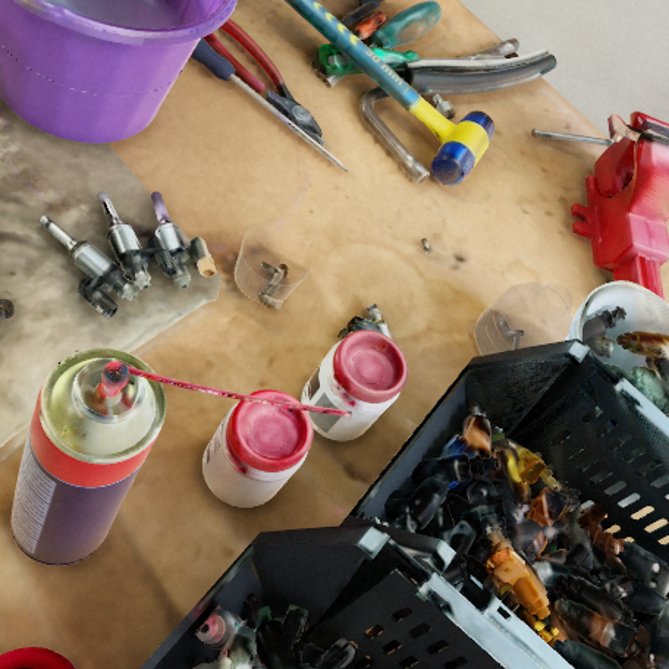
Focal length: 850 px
So how far away from us is the black parts basket near (523, 402) in this picture?
[A] 148 millimetres
[B] 579 millimetres
[C] 293 millimetres
[D] 75 millimetres
[B] 579 millimetres
How far is the spray can near (71, 492) from me, looking through this camera?
[A] 391 millimetres
[B] 1146 millimetres
[C] 669 millimetres
[D] 1964 millimetres
[A] 391 millimetres
Find the distance between the spray can near (71, 492) and the red vice near (624, 176).
[A] 273 millimetres
[B] 407 millimetres
[C] 607 millimetres
[D] 906 millimetres
[C] 607 millimetres
How far is the red vice near (624, 176) from where the picture was taken?
[A] 7507 millimetres
[B] 1684 millimetres
[C] 3555 millimetres
[D] 798 millimetres
[D] 798 millimetres
